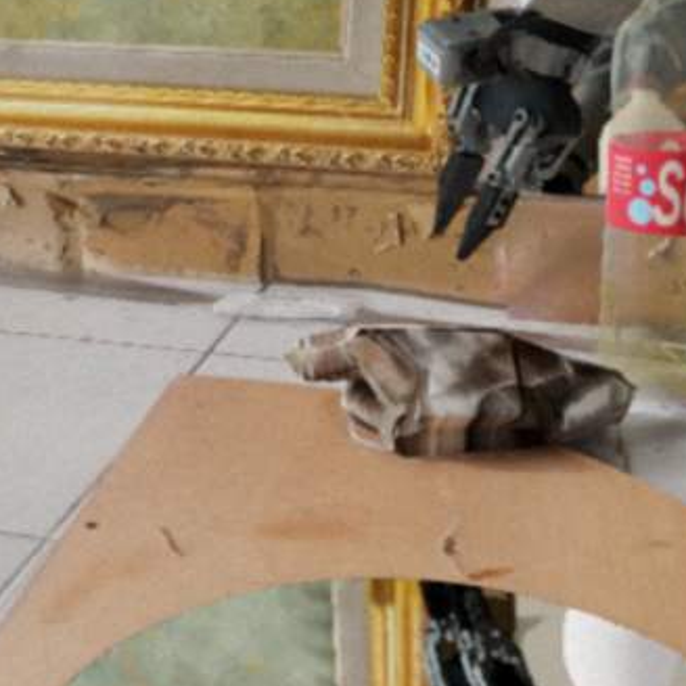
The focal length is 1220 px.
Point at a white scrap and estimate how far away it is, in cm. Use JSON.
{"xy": [279, 304], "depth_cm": 104.0}
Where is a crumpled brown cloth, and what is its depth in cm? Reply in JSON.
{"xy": [515, 394], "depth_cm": 74.8}
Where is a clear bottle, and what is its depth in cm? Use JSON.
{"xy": [682, 189], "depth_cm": 81.1}
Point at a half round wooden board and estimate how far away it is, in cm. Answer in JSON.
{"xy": [229, 473], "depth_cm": 73.1}
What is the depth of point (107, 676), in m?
0.53
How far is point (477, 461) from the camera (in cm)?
75.0
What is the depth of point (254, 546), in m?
0.65
